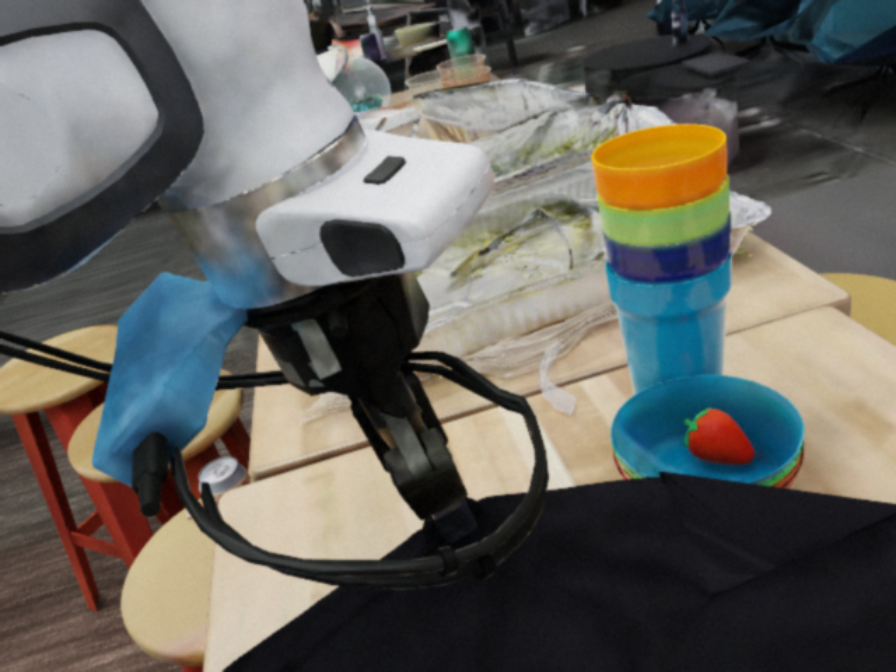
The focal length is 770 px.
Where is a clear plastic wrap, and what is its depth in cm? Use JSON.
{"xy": [515, 354], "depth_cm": 74.5}
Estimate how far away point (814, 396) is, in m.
0.62
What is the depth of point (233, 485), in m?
1.02
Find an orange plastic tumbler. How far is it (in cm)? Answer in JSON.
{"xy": [634, 161], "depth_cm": 56.4}
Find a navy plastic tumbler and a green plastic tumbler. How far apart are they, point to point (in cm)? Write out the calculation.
Navy plastic tumbler: pixel (654, 259), depth ~ 51.5 cm
Green plastic tumbler: pixel (648, 228), depth ~ 50.5 cm
Offset in the image plane ~ 2.0 cm
Depth offset = 51.5 - 50.5 = 1.0 cm
Distance = sqrt(offset in the image plane**2 + depth offset**2) = sqrt(2.0**2 + 1.0**2) = 2.2 cm
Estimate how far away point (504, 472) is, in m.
0.62
